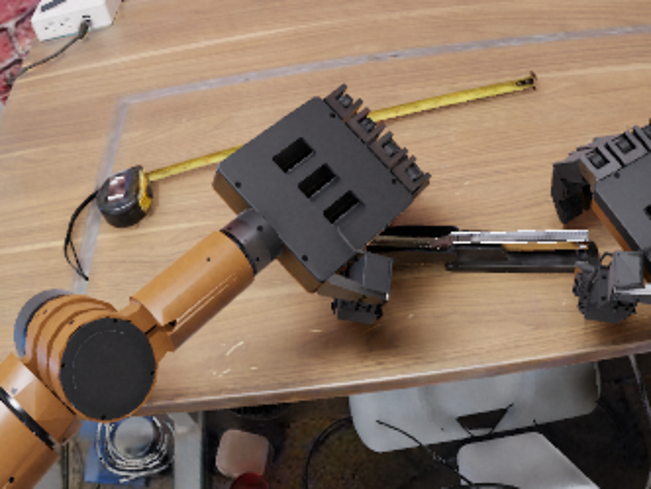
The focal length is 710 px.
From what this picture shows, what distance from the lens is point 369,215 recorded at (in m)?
0.577

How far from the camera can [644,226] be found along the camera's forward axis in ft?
1.729

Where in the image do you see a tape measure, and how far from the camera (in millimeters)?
[128,197], 795 millimeters

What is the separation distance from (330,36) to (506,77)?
0.261 meters

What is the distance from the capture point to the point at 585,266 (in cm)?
64.8

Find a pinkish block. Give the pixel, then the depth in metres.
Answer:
(251, 456), 1.488 metres

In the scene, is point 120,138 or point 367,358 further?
point 120,138

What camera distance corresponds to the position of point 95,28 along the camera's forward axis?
3.586 ft

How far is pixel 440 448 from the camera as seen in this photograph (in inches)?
57.84

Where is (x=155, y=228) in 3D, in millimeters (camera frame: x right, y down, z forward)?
(-196, -18, 805)

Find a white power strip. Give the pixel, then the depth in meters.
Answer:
(63, 16), 1.068 meters

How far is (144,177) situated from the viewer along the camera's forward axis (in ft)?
2.681

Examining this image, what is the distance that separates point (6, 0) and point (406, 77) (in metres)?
0.736

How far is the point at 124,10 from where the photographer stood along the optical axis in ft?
3.654

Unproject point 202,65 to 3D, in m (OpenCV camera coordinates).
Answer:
(-0.178, -0.250, 0.977)

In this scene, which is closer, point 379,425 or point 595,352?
point 595,352

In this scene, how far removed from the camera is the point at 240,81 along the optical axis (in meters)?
0.940

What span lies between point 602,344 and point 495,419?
3.007 feet

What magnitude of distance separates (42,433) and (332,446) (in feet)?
3.598
